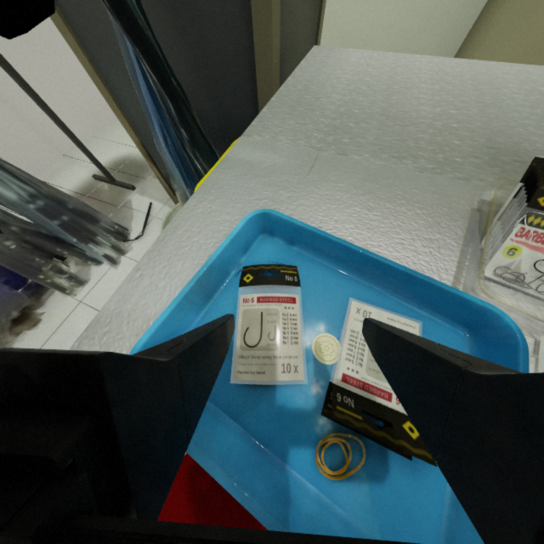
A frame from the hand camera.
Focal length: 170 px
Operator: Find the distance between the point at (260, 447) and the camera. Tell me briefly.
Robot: Depth: 13.6 cm.
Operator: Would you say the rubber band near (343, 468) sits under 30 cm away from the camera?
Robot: yes
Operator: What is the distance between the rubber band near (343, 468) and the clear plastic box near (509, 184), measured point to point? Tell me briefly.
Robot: Estimated: 37.4 cm.
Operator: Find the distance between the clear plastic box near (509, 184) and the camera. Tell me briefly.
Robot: Approximately 22.5 cm.
